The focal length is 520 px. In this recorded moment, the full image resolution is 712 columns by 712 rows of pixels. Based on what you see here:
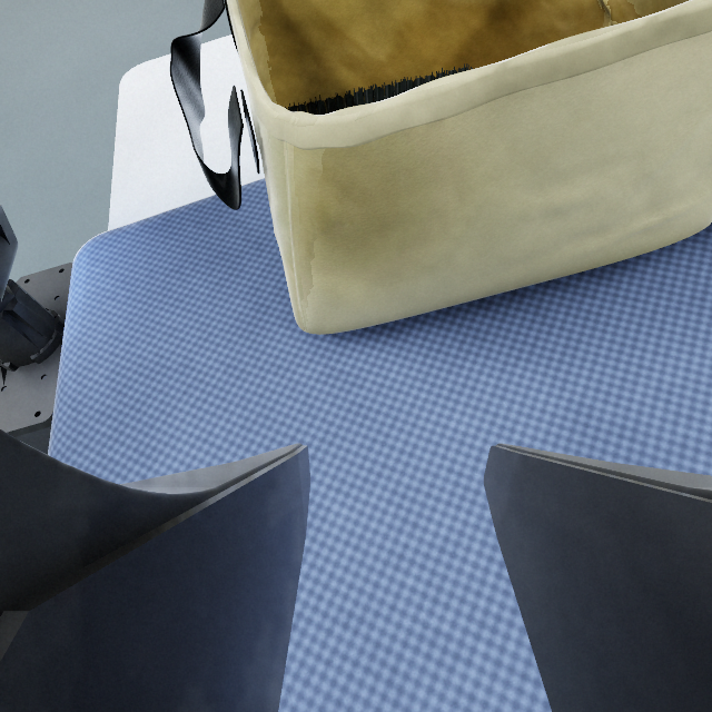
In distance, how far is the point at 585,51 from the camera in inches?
7.24

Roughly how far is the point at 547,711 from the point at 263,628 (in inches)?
7.50

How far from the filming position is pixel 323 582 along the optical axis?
0.796 ft

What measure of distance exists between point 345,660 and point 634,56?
0.866ft

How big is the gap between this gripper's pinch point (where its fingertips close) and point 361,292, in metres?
0.17

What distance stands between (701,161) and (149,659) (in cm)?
30.0

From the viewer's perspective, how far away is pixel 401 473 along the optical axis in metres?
0.26

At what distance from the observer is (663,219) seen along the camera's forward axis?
277 millimetres

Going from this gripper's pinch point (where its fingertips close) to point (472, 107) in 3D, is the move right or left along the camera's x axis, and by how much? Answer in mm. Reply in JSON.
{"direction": "right", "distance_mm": 34}

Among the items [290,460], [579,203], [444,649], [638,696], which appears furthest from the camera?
[579,203]

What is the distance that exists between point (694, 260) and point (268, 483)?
12.50 inches

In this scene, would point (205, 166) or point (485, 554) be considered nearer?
point (485, 554)

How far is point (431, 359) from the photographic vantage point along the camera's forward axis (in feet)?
0.97

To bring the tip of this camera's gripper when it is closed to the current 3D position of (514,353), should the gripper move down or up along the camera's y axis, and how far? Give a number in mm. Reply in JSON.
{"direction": "up", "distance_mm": 24}

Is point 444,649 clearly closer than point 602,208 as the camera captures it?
Yes

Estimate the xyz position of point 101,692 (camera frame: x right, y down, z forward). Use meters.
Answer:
(-0.013, 0.017, 0.027)

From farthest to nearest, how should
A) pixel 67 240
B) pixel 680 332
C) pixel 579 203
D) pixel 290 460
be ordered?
pixel 67 240, pixel 680 332, pixel 579 203, pixel 290 460

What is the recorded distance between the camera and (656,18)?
18.1 centimetres

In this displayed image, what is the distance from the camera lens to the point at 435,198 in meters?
0.22

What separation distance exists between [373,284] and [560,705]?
0.21 m

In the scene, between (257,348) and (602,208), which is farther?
(257,348)

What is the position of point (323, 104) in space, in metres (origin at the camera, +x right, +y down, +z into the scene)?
(-0.024, -0.183, 0.379)

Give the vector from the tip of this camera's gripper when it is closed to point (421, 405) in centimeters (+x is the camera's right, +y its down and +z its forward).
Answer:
(2.6, 0.4, 17.1)

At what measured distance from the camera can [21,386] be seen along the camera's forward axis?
1.590 feet

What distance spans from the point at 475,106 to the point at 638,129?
3.09 inches

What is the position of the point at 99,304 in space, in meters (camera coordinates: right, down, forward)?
(-0.183, -0.037, 0.373)

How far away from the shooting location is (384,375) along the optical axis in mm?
296
